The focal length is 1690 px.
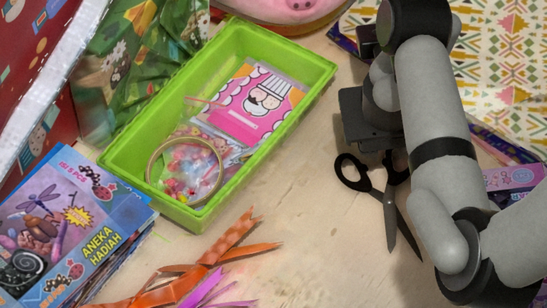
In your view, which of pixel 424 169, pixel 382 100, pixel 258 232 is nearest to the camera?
pixel 424 169

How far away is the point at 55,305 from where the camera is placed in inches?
68.83

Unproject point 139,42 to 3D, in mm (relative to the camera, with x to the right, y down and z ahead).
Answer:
(-147, -122, 1848)

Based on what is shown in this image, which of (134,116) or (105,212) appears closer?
(105,212)

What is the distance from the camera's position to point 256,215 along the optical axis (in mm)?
1878

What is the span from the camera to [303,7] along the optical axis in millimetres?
1915

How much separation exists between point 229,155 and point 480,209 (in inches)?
19.25

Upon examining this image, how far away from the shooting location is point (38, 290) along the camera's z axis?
1.747 meters

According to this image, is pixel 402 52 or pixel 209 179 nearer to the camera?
pixel 402 52

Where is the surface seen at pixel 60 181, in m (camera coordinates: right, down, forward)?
(-0.229, 0.030, 1.816)

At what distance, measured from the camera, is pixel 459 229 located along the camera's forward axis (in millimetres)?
1480

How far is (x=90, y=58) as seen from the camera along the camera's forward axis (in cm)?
179.8

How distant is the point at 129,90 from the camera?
6.131 feet

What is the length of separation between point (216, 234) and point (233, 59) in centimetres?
24.1

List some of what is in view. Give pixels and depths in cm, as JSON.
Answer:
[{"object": "black handled scissors", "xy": [388, 199], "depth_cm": 187.7}, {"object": "long white strip", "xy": [77, 37], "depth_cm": 178.8}, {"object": "orange ribbon strips", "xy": [140, 296], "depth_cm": 179.3}, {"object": "tape roll", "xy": [160, 150], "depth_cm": 189.9}]

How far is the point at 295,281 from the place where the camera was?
5.985ft

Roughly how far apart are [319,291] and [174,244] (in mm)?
171

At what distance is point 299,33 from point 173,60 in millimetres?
184
